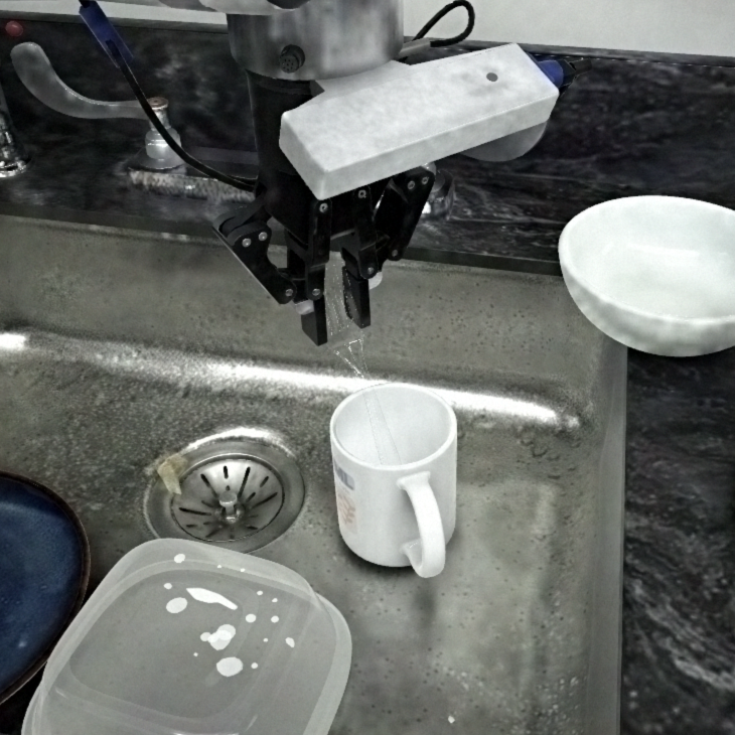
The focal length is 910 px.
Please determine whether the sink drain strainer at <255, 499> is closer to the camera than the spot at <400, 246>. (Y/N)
N
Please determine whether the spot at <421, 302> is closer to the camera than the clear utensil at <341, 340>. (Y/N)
N
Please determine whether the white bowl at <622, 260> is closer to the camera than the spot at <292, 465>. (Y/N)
Y
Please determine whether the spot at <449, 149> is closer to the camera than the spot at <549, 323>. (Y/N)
Y
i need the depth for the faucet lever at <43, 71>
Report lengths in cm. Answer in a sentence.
The faucet lever at <43, 71> is at a depth of 67.7 centimetres.
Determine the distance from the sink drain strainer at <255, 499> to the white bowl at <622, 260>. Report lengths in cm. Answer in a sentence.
The Euclidean distance from the sink drain strainer at <255, 499> to the white bowl at <622, 260> measures 31.8 centimetres.
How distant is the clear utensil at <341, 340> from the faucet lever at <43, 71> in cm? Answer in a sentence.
The actual distance between the faucet lever at <43, 71> and the clear utensil at <341, 340> is close to 31.7 centimetres.
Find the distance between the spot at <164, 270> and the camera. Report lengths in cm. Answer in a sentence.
The depth of the spot at <164, 270> is 71.2 centimetres.
